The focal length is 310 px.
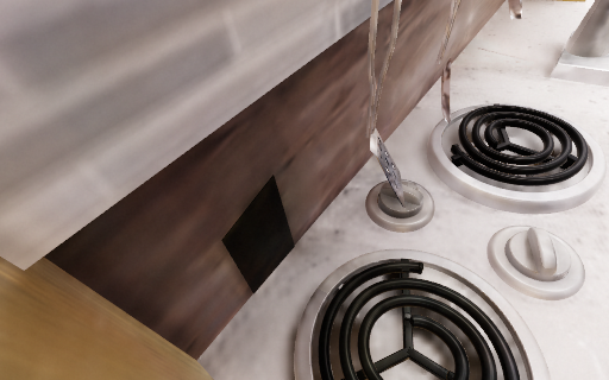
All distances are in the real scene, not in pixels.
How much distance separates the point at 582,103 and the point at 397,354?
0.319 m

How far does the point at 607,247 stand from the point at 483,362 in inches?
5.17

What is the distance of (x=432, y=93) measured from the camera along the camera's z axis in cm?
35.7

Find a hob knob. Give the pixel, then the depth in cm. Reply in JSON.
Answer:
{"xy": [538, 258], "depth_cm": 19.0}

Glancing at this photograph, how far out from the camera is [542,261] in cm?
18.6

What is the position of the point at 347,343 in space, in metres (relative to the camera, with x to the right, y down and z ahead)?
(0.024, 0.086, 0.171)

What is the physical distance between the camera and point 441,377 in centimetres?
16.0

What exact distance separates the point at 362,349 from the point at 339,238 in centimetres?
8.9

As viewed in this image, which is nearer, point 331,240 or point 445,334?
point 445,334

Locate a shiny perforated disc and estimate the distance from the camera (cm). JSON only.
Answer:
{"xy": [445, 78], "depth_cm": 21.1}

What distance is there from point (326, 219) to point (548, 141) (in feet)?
0.636

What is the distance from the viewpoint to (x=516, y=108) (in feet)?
0.947

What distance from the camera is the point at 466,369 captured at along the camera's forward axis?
15.5cm

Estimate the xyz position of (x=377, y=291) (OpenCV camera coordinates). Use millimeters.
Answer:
(45, 63, 189)

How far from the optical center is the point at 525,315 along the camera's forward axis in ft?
0.606

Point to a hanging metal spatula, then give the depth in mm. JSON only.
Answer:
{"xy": [388, 162], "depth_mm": 179}

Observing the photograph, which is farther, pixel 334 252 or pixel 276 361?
pixel 334 252

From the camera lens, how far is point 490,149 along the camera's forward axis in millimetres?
256

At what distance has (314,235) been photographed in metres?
0.245
